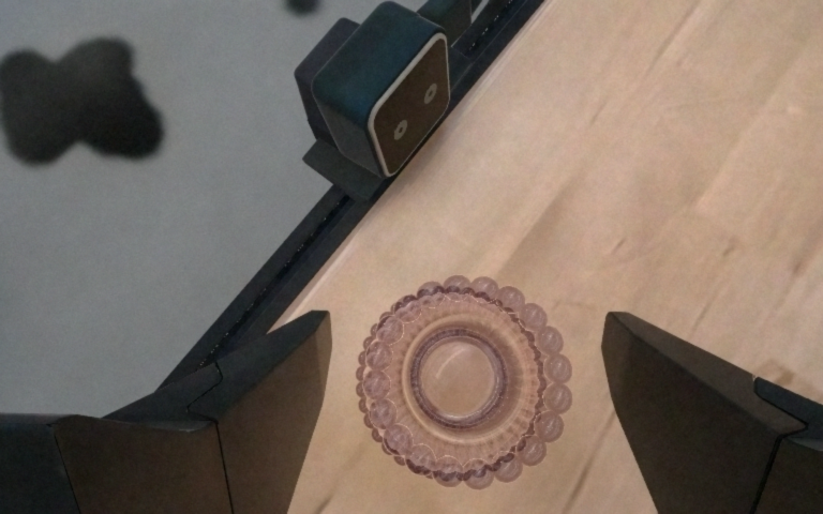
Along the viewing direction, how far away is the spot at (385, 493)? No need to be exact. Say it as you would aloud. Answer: Seventeen centimetres
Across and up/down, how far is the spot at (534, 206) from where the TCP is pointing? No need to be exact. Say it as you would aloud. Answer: Three centimetres to the right, zero centimetres up
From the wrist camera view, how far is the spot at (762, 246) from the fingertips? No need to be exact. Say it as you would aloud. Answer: Fifteen centimetres
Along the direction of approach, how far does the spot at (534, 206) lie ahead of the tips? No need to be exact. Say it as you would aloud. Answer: Nine centimetres
